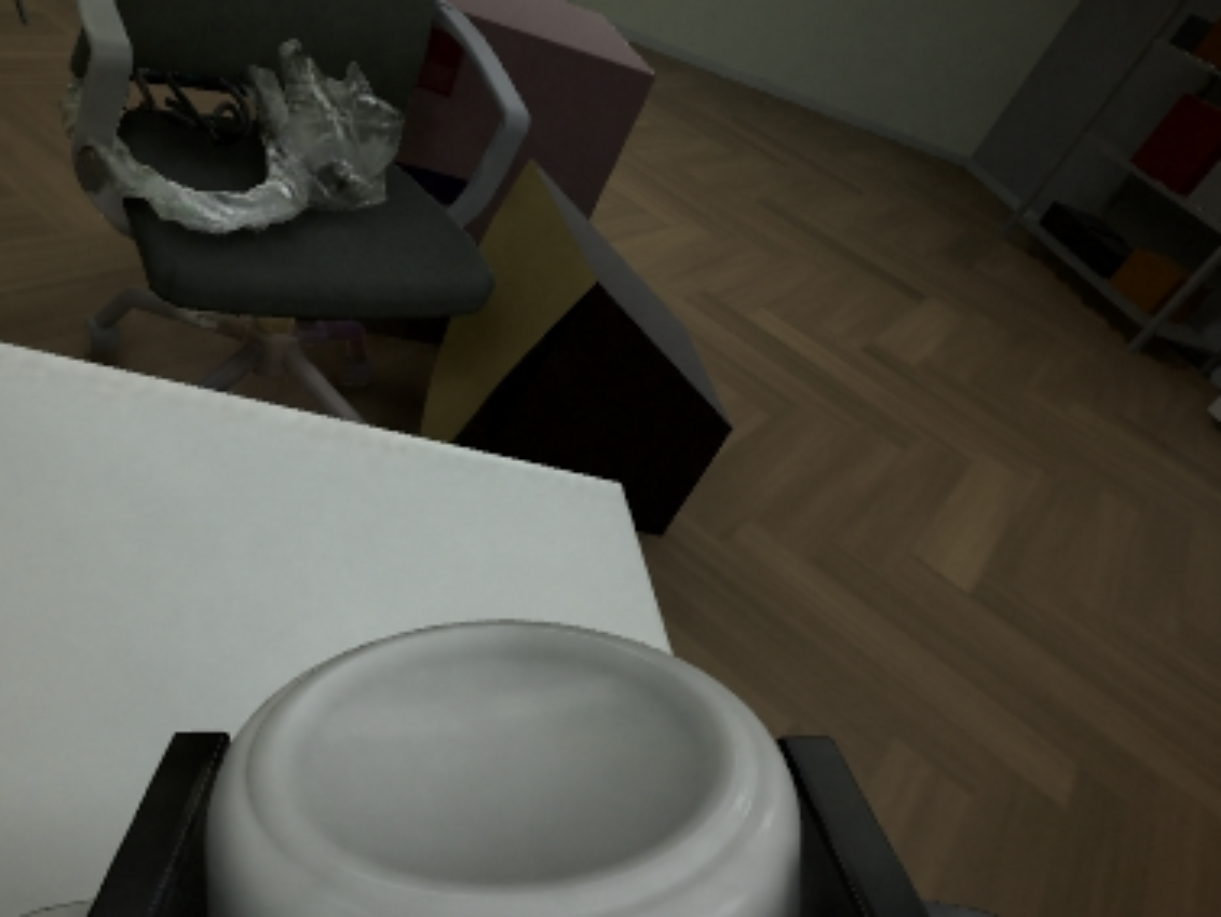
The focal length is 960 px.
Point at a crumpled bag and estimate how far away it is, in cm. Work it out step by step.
Pixel: (341, 173)
Edges: (291, 130), (404, 113)
Size in the image = √((404 − 291)² + (130 − 113)²) = 114 px
Physical size ≈ 15.6 cm
Depth = focal length × physical size ÷ size in the image = 960 × 15.6 ÷ 114 = 131.4 cm
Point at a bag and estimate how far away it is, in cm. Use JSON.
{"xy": [283, 163], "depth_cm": 123.6}
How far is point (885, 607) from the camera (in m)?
1.855
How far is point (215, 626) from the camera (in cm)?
36.5
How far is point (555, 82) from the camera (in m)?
1.669
